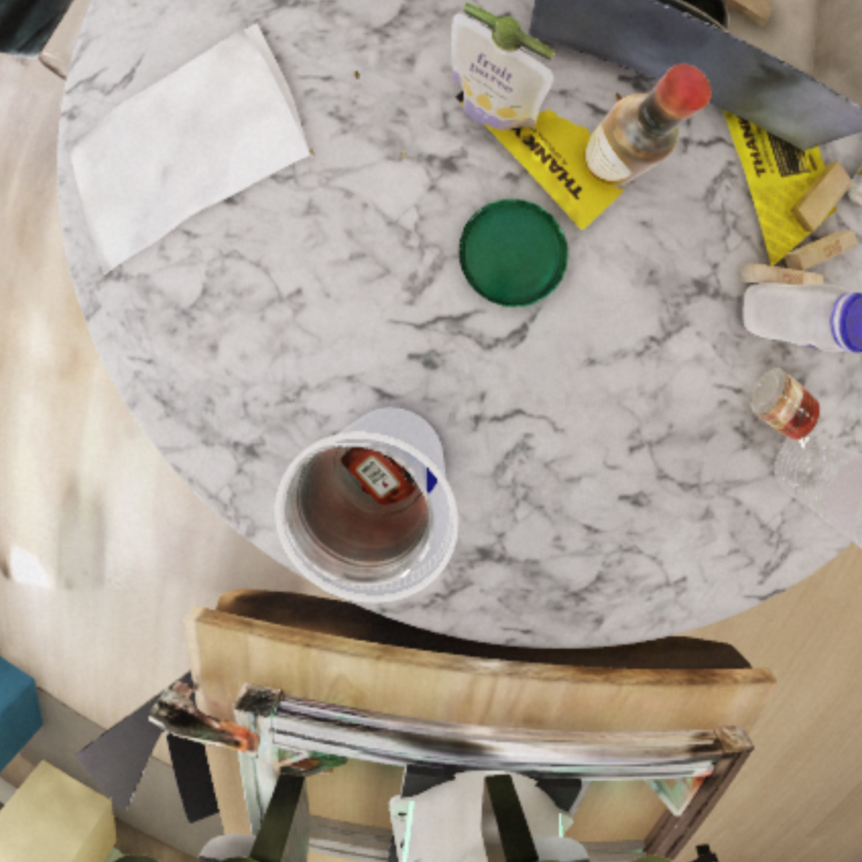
you're the gripper. is the yellow leaflet @ (580, 202) less than 7 inches from your fingertips? True or false?
False.
How far do I shift left or right to line up with the point at (330, 505)? Use a full sentence.
The sideways correction needed to align the end effector with the point at (330, 505) is 2.1 inches left.
Is the gap between the fingertips and the point at (493, 161) smaller than 20 inches? True or false?
True.
I want to point straight at the point at (330, 505). In my camera view, up or down? Use a full sentence.
In my own camera frame, to point at the point at (330, 505) I have to go up.
